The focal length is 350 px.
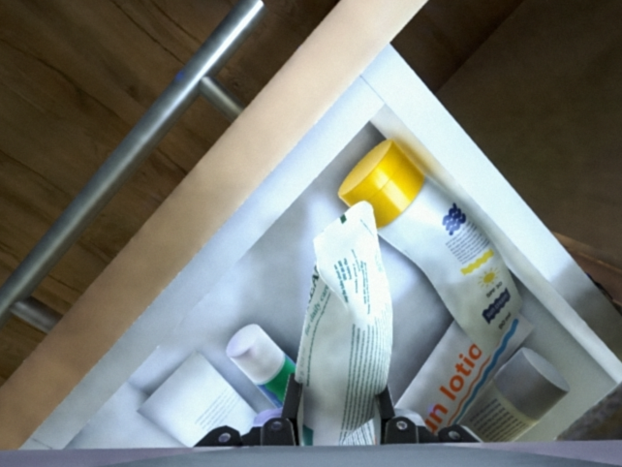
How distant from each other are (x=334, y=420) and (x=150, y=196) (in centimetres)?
85.5

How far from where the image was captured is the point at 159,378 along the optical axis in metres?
0.23

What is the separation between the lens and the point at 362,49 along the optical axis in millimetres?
102

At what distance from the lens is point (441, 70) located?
84.9 centimetres

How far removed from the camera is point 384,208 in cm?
17.0

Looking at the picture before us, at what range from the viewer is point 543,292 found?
0.638 ft

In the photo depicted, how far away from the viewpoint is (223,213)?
4.49 inches

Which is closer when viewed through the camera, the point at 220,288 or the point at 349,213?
the point at 349,213

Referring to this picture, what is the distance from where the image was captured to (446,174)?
15.2 cm

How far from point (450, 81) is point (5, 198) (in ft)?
3.49

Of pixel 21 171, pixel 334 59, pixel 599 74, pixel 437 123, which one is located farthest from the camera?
pixel 21 171

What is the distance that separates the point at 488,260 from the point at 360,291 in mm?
96

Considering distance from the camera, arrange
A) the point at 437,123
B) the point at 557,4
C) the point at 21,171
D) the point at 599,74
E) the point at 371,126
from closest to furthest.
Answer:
1. the point at 437,123
2. the point at 371,126
3. the point at 599,74
4. the point at 557,4
5. the point at 21,171

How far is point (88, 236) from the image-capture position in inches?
36.15

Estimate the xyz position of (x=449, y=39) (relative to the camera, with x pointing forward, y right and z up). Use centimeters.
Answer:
(82.9, 33.9, 47.6)

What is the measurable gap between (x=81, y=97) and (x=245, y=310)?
0.85m

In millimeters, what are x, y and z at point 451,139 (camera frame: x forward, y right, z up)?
(141, 59, 39)

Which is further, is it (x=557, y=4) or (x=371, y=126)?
(x=557, y=4)

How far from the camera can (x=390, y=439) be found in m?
0.13

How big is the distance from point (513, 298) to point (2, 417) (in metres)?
0.25

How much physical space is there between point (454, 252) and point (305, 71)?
125 mm

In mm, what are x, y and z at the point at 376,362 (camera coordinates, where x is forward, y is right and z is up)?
(150, 28, -55)
